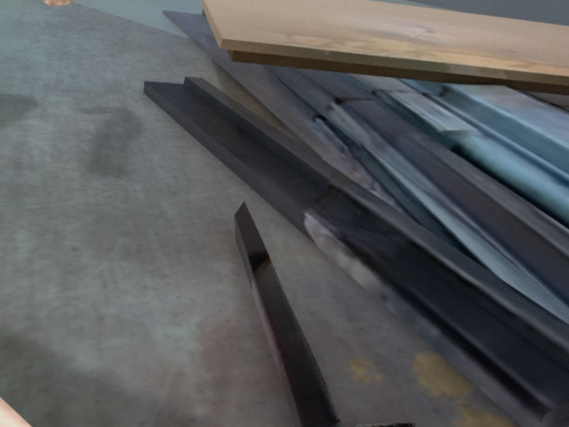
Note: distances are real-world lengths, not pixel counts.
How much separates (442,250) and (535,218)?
80 mm

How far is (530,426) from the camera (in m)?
0.33

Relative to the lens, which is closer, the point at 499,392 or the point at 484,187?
the point at 499,392

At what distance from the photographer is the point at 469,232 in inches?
20.03

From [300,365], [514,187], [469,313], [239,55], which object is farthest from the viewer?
[239,55]

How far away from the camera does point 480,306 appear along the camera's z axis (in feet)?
1.36

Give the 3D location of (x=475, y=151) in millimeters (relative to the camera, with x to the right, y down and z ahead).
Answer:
(195, -63, 621)

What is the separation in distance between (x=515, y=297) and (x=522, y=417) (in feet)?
0.32

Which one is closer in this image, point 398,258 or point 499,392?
point 499,392

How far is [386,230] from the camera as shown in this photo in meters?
0.50

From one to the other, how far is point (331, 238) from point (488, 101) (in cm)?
30.1

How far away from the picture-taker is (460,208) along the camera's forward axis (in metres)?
0.53

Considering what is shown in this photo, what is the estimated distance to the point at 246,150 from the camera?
2.113 feet

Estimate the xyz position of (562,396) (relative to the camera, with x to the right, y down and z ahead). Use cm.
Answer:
(15.5, 10.2, 33.8)

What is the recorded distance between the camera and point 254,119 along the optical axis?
712 millimetres

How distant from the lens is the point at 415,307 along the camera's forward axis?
40.4 centimetres

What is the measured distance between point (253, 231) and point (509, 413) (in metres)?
0.22
